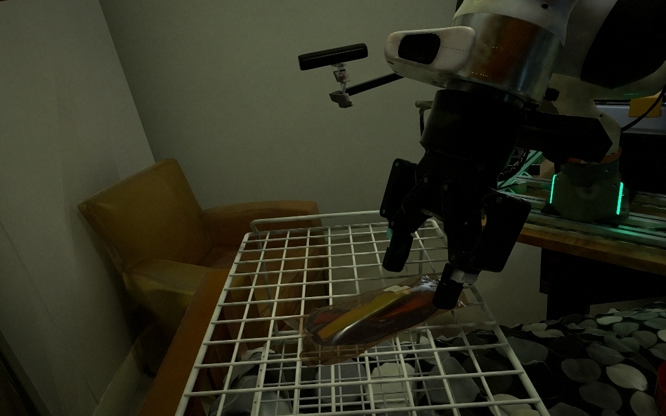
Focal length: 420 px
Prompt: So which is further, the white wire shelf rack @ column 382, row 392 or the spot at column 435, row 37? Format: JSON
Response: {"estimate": "white wire shelf rack @ column 382, row 392"}

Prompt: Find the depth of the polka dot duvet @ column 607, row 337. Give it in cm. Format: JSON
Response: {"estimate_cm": 75.8}

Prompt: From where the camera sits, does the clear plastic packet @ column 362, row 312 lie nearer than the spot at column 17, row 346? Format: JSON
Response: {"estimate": true}

